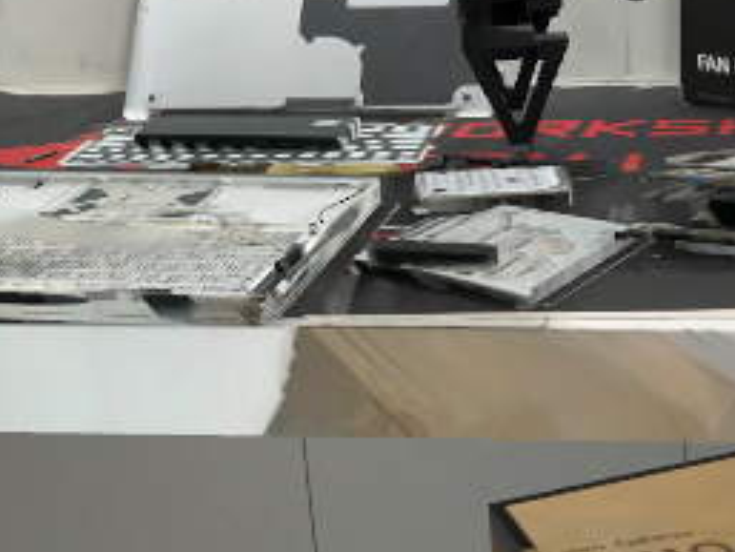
**Question:** dist the silver hard drive at pixel (436, 190) to the silver laptop chassis at pixel (92, 258) (millimetres)?
**Answer:** ~243 mm

**Question:** The point at (404, 64) or the silver laptop chassis at pixel (92, 258): which one is farther away from the camera?
**Answer:** the point at (404, 64)

**Question:** Could you estimate how far the silver hard drive at pixel (436, 190) is from the camera (millimetres)?
**Answer:** ~1039 mm

**Question:** If I'm looking through this camera, how far away is the point at (507, 7) (millimetres)?
**Answer:** ~1050 mm

